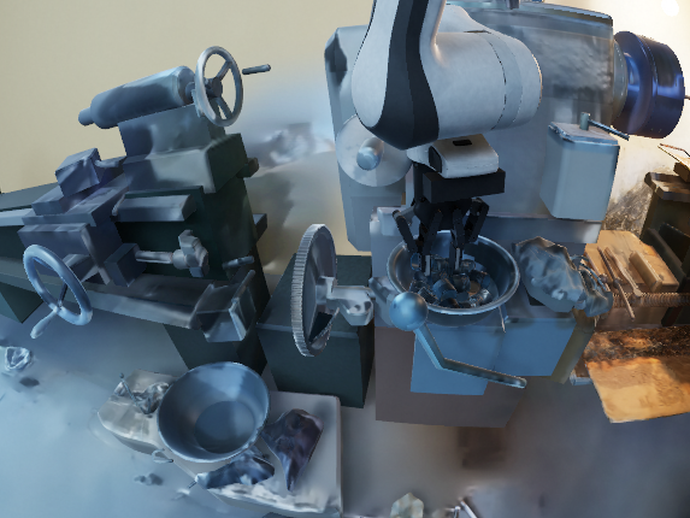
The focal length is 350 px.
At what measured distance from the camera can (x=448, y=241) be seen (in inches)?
22.89

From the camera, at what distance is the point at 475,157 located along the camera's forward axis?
0.332 m

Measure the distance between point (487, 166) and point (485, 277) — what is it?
253 millimetres

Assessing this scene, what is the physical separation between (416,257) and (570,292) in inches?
9.89

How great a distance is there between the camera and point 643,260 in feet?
2.020

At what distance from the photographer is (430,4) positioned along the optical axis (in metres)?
0.183

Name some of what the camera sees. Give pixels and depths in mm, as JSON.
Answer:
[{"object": "crumpled rag", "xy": [559, 289], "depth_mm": 440}, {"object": "metal pot", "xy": [229, 415], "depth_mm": 957}, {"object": "metal box", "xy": [576, 188], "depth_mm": 443}, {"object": "flat rectangular sheet", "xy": [670, 357], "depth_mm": 551}]

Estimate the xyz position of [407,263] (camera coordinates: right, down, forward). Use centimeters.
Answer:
(10.2, 0.7, 57.1)

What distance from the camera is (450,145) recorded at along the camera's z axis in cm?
34.6

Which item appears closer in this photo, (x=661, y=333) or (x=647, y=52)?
(x=647, y=52)

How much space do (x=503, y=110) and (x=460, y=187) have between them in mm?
108

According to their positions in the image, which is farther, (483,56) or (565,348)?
(565,348)

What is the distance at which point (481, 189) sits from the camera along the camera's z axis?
0.360 meters

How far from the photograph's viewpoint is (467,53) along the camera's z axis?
233 millimetres

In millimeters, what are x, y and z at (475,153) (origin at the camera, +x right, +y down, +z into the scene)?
(135, -106, 335)

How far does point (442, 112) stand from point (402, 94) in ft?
0.120

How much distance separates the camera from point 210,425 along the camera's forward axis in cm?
92.4

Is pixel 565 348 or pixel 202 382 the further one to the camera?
pixel 202 382
